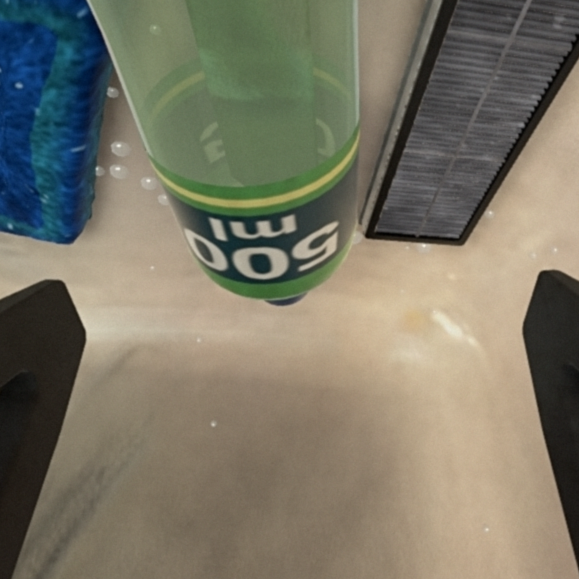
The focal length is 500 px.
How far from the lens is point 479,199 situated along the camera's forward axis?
0.188 m

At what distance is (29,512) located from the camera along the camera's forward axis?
0.268ft

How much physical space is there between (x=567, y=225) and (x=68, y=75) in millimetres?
178

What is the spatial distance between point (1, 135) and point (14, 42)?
0.118 feet

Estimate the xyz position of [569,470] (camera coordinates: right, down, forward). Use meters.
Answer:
(0.040, 0.025, 0.068)

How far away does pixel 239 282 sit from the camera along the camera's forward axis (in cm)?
15.9

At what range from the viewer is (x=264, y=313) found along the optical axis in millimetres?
266

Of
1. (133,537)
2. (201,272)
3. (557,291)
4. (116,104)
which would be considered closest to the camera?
(557,291)

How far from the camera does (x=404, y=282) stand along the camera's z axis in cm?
25.2

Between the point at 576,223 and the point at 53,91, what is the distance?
18.3 cm

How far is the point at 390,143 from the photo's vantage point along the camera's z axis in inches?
6.71

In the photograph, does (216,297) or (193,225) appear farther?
(216,297)

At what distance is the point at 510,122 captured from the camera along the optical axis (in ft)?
0.514

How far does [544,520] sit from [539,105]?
6.54 inches

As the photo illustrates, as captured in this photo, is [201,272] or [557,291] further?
[201,272]

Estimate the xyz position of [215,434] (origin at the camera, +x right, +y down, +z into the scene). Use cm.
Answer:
(-3.3, 6.7, 24.8)

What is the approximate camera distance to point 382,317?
270 millimetres
